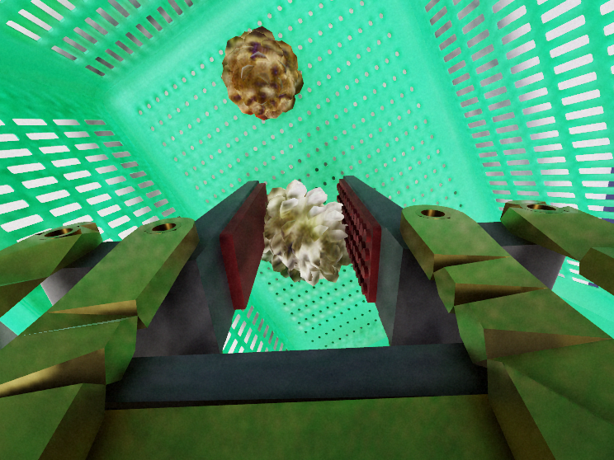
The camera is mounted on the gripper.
The brown pine cone at 270,62 has a depth from the camera of 136 mm.
The green plastic basket at 15,77 has a depth from the camera of 118 mm.
The frosted pine cone at 318,255 has a depth from the camera of 82 mm.
The spot at 135,163 has a depth from the camera of 175 mm.
